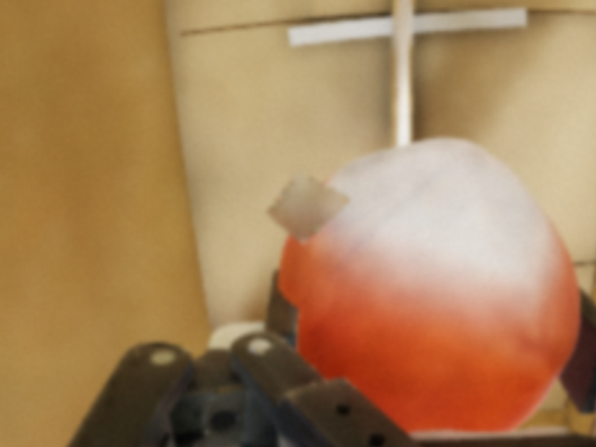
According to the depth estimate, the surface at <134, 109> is 0.220 meters from the camera.
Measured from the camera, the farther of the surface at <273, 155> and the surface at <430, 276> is the surface at <273, 155>.
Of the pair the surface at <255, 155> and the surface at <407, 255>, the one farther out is the surface at <255, 155>.
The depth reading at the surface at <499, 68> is 0.252 meters.
